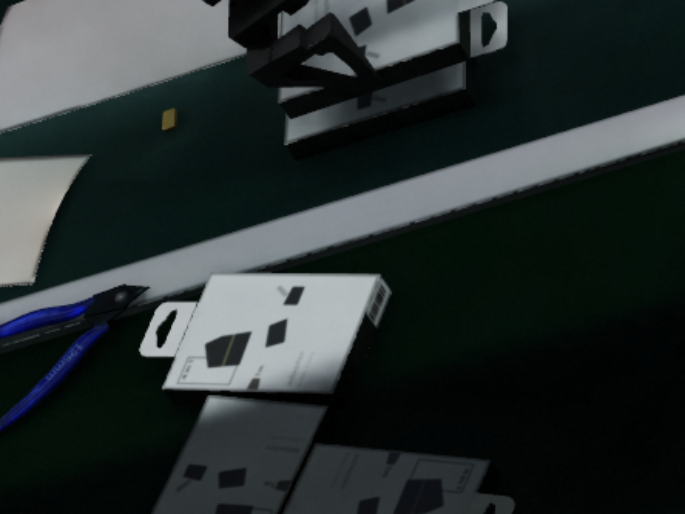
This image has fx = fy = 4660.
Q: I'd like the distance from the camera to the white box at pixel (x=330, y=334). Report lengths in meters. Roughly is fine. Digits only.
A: 3.0
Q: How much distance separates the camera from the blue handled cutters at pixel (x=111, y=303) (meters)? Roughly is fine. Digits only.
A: 3.1
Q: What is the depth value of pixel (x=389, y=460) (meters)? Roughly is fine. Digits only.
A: 2.9
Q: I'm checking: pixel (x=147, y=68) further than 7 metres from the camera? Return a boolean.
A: False
